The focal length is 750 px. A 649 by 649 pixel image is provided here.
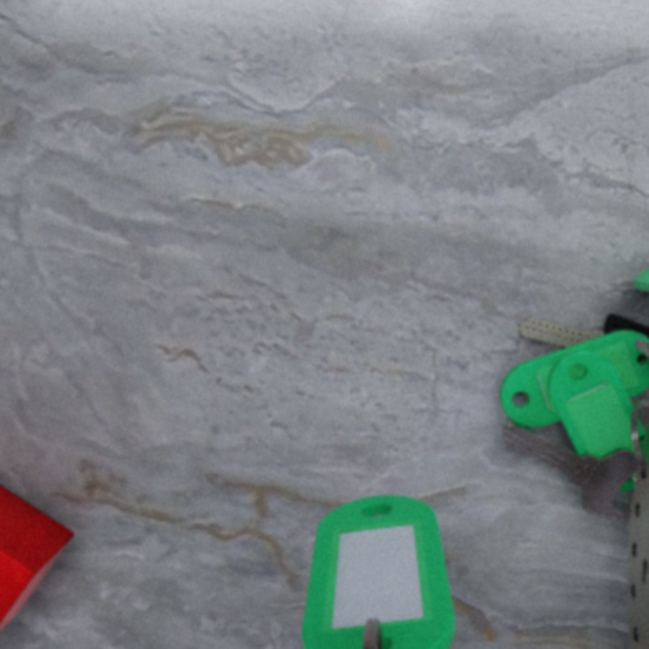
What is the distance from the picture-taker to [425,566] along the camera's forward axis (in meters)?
0.119

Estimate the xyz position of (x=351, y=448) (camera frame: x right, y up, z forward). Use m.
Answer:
(0.009, -0.039, 0.237)

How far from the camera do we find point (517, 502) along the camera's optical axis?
23.6 cm

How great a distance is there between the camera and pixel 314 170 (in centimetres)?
22.9

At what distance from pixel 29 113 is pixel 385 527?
169 mm

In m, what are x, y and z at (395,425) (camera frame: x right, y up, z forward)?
(0.023, -0.032, 0.235)

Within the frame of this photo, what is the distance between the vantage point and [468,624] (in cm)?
24.1

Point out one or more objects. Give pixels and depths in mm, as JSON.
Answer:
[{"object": "green key tag", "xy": [375, 591], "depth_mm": 115}]

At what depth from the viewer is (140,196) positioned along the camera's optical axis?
23.2 centimetres

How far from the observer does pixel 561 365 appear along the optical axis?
0.220 meters

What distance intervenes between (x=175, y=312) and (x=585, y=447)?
134 mm

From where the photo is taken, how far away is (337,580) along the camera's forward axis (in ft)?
0.394

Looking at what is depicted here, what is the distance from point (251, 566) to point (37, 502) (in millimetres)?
68

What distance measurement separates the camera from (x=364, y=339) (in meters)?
0.233

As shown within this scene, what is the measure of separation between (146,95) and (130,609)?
0.158m
